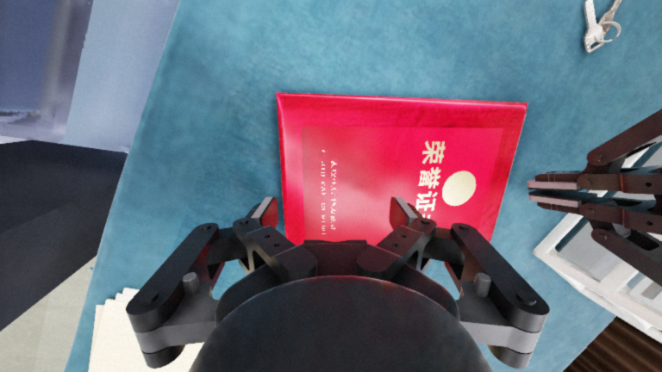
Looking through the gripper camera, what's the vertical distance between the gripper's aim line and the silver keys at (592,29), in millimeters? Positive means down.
-137
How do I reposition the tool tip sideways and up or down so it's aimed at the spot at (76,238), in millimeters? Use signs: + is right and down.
-353, +98
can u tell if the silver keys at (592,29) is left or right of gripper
right
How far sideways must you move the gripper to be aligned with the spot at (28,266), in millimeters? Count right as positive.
-339
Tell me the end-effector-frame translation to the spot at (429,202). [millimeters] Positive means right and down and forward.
+91, +12, +34
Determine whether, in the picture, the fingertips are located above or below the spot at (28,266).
above
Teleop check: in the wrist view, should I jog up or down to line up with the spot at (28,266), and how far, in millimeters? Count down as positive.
+95
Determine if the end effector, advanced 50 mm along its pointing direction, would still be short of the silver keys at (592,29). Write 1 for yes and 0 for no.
1
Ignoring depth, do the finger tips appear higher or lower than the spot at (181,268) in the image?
higher
